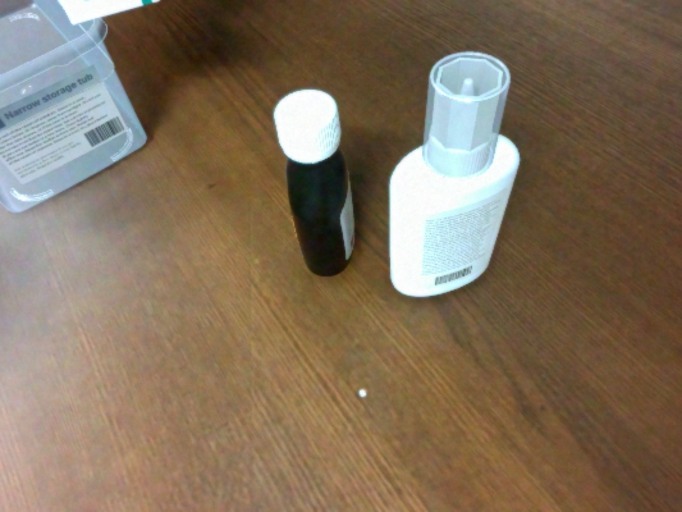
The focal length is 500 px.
Prompt: Depth estimate for point [642, 110], please. Answer in millimeters. Return JSON.
Response: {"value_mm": 369}

Prompt: Which one is more distant from the lens: point [114, 42] or the dark bottle seen at [307, 184]? Return JSON.
Response: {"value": "point [114, 42]"}

Prompt: Is it point [625, 118] or the white bottle seen at [449, 234] that's farther from the camera? Return JSON.
Response: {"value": "point [625, 118]"}

Prompt: Guess how far point [329, 184] is from the lens. Answer in millimeters. Return JSON.
Response: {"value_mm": 252}

Prompt: Order point [49, 325] and point [401, 443] by distance to the camera: which is closest? Return JSON.
Response: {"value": "point [401, 443]"}

